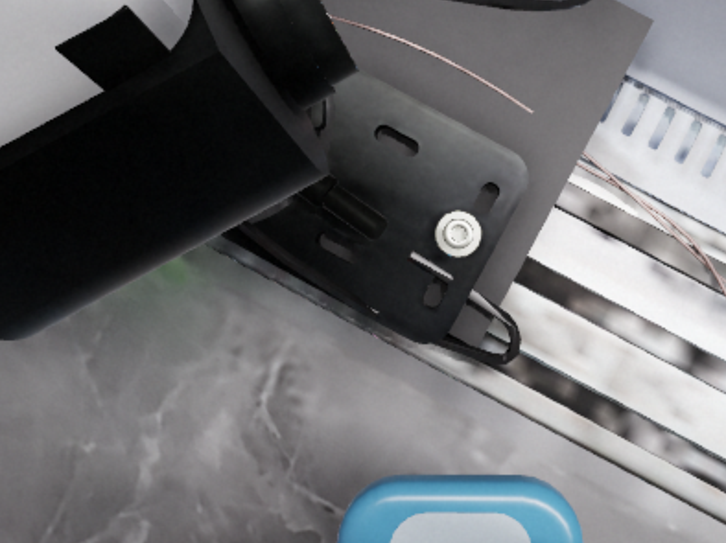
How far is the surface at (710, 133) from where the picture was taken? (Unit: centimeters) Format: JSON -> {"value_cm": 26.3}
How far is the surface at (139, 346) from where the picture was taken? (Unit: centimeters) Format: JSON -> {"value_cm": 28.5}
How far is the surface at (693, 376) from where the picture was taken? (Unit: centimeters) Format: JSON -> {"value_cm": 26.0}
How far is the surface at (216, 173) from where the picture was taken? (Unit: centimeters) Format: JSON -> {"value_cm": 13.0}
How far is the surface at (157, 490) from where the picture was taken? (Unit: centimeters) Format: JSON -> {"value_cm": 28.5}
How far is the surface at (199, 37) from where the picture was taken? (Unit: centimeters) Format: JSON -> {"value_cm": 10.6}
